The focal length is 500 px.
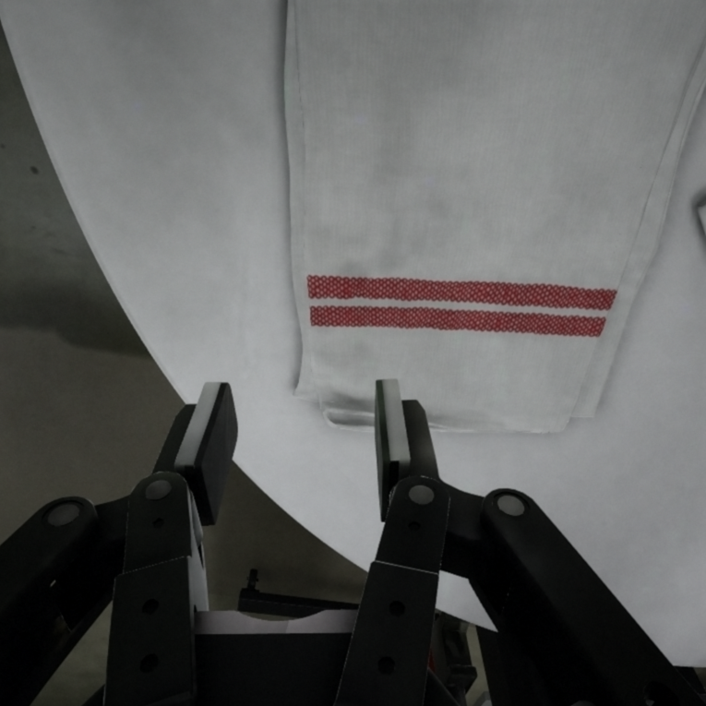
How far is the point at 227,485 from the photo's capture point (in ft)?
4.448

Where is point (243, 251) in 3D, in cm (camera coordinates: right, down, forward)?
(-4.9, -4.5, 22.2)

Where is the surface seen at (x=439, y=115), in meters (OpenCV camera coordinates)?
(0.032, -0.089, 0.187)

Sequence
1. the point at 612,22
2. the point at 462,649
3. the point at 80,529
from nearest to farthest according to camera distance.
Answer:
the point at 80,529
the point at 612,22
the point at 462,649

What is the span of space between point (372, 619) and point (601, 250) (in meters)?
0.191

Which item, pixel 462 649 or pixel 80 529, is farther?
pixel 462 649

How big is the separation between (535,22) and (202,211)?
0.143 meters

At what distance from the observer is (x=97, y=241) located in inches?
8.66

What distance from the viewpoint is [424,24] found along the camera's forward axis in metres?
0.171

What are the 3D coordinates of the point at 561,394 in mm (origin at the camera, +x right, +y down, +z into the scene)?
(107, 21, 258)

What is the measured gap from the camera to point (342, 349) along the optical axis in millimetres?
242

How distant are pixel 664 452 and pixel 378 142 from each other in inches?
9.41

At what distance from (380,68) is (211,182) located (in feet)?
0.262

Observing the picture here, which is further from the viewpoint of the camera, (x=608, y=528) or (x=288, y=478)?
(x=608, y=528)

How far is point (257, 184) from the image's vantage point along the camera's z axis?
0.207 meters

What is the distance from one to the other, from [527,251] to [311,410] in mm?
135

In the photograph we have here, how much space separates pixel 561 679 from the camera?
8.8 cm

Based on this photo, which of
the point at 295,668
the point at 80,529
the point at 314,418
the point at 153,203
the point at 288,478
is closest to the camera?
the point at 295,668

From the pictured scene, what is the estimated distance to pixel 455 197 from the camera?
20.4 cm

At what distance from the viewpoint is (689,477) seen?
29.9cm

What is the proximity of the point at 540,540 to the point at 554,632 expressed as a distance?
16 millimetres

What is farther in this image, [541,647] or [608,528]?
[608,528]

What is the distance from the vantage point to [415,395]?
0.846ft
